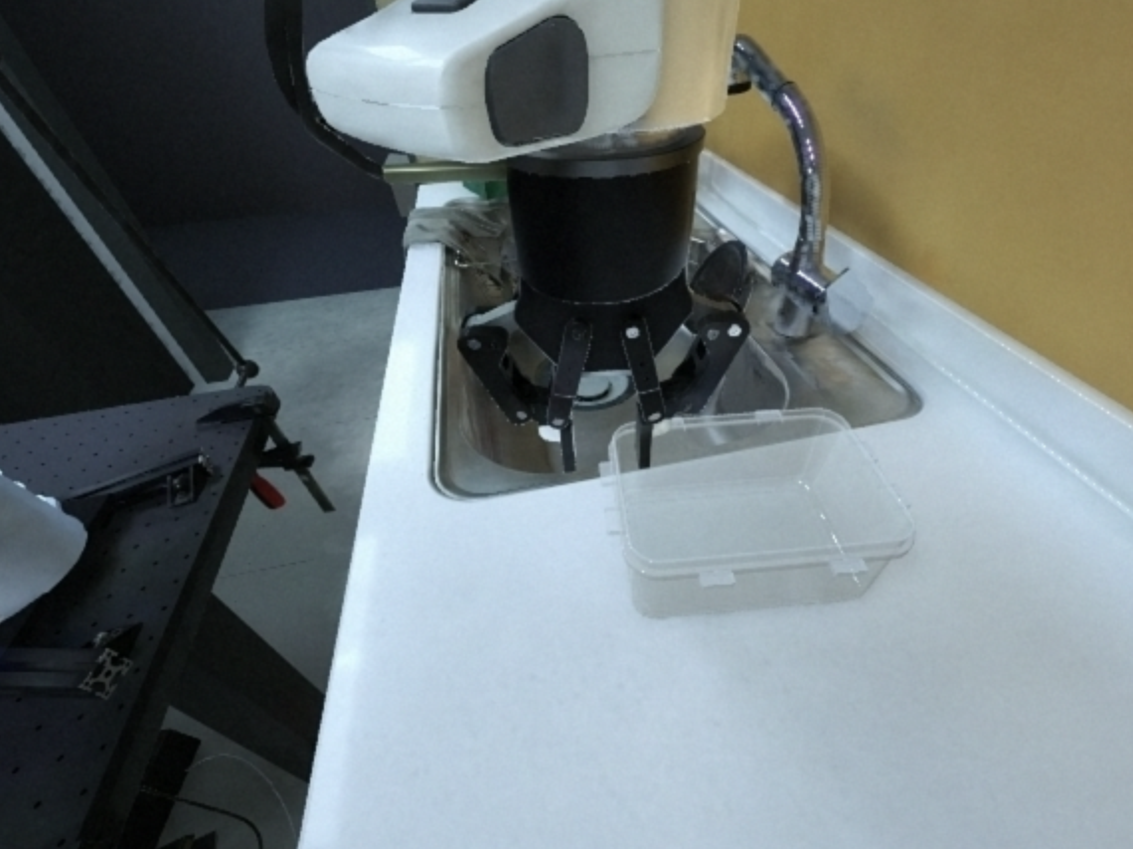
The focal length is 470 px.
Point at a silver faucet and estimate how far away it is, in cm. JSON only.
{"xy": [792, 317], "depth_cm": 57.4}
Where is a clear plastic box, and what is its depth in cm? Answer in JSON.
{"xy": [716, 539], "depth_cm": 36.4}
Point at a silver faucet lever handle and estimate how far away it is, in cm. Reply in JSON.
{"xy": [847, 303], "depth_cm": 47.9}
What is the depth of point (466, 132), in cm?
10.4
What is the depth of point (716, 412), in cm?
74.5
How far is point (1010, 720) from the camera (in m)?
0.275
